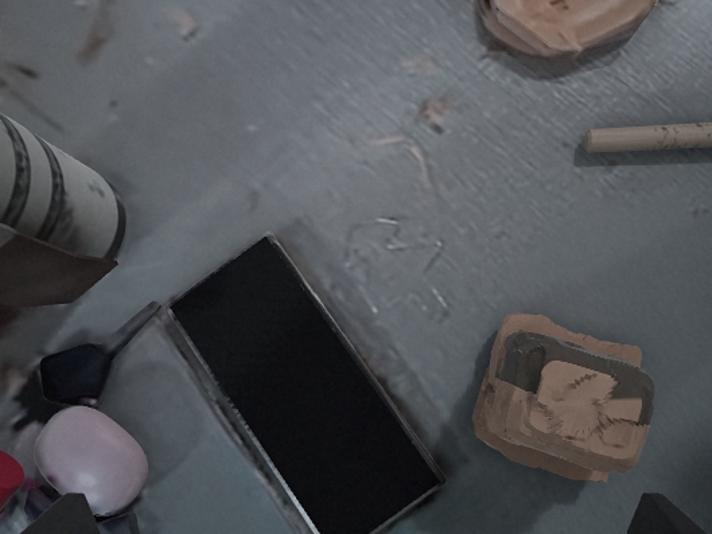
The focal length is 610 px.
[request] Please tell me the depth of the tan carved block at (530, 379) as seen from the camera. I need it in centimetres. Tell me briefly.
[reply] Estimated at 25.2 centimetres.
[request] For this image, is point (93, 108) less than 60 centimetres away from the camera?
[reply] Yes
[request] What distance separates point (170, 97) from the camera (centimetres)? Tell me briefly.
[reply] About 37.2 centimetres from the camera.
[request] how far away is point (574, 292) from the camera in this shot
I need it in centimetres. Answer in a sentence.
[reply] I'd estimate 32.9 centimetres.
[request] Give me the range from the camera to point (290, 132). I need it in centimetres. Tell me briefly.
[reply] Around 36.0 centimetres.
